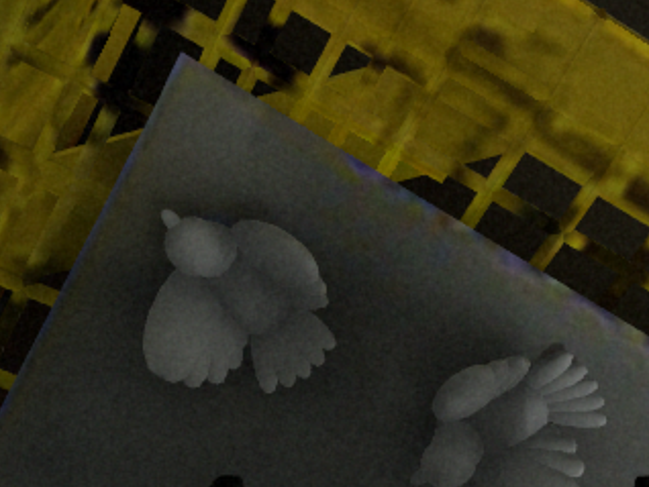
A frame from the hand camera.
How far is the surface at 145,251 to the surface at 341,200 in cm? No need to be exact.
3 centimeters
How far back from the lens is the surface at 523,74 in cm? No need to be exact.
15 centimeters
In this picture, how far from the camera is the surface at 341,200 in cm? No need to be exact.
15 centimeters
